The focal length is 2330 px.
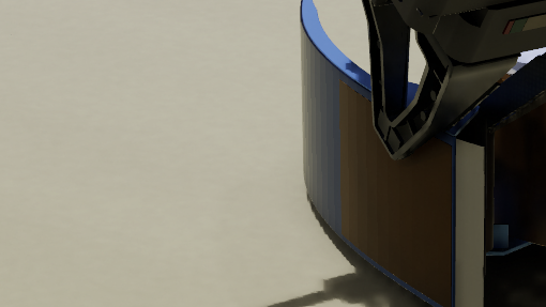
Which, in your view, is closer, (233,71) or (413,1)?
(413,1)

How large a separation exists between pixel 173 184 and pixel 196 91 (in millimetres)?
79

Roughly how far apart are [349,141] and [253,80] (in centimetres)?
15.5

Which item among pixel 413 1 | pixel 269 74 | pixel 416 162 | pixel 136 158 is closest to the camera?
pixel 413 1

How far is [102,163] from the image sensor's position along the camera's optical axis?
0.77 m

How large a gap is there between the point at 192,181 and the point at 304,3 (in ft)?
0.23

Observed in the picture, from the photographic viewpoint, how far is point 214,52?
860mm

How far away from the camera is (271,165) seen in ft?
2.51

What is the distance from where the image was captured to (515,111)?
2.108 ft

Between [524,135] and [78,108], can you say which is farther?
[78,108]

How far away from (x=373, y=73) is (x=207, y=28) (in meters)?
0.24

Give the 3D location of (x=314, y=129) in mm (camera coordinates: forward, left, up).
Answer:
(717, -13, 7)

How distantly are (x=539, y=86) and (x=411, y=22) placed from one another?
7.9cm

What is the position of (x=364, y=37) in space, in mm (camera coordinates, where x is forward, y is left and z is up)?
(869, -34, 43)

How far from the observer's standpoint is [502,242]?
0.69 meters

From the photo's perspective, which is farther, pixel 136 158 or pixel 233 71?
pixel 233 71

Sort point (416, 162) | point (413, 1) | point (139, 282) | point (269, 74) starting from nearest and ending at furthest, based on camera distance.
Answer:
1. point (413, 1)
2. point (416, 162)
3. point (139, 282)
4. point (269, 74)

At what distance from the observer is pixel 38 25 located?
0.89m

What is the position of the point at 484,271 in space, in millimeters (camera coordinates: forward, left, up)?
(666, -60, -34)

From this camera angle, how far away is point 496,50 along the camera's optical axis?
575 mm

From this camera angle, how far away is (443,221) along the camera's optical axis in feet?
2.10

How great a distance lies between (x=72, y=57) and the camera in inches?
33.93

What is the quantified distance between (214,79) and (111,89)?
0.04 metres
